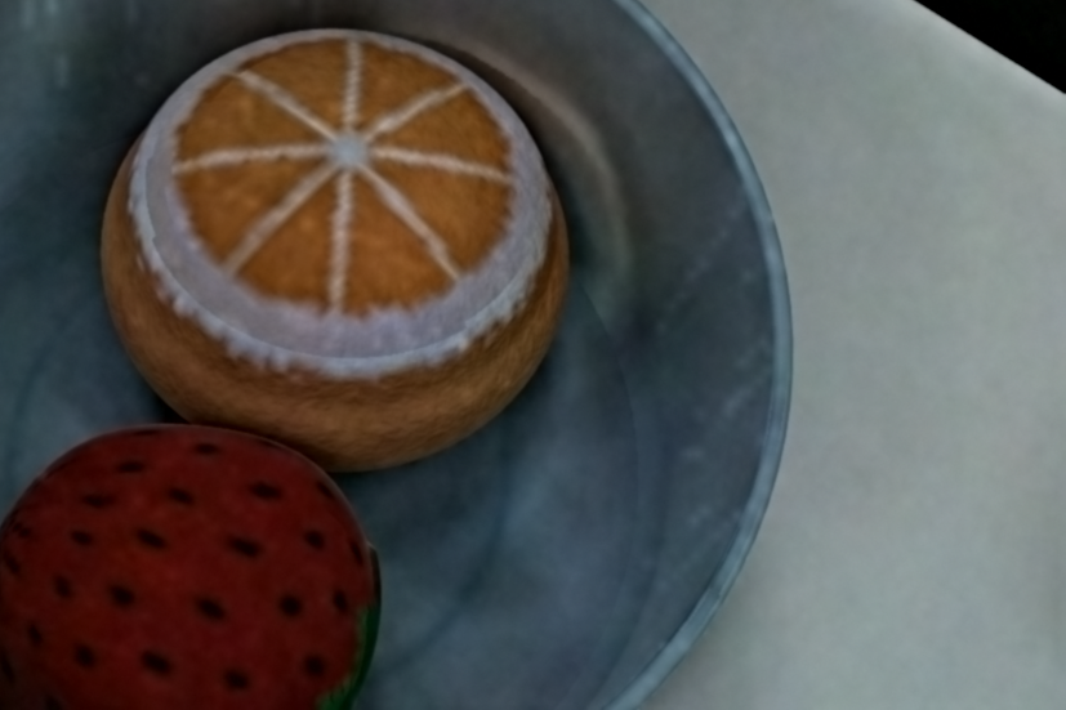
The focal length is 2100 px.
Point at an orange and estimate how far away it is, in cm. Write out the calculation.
Pixel: (290, 170)
Endpoints: (120, 169), (558, 323)
Size in pixels = sqrt((558 - 120)^2 + (323 - 169)^2) = 464 px
Physical size ≈ 5.5 cm
Distance from the camera = focal length * physical size / size in pixels = 2100 * 5.5 / 464 = 24.9 cm
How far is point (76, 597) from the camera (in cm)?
21.6
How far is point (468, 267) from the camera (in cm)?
23.9
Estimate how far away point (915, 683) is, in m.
0.26
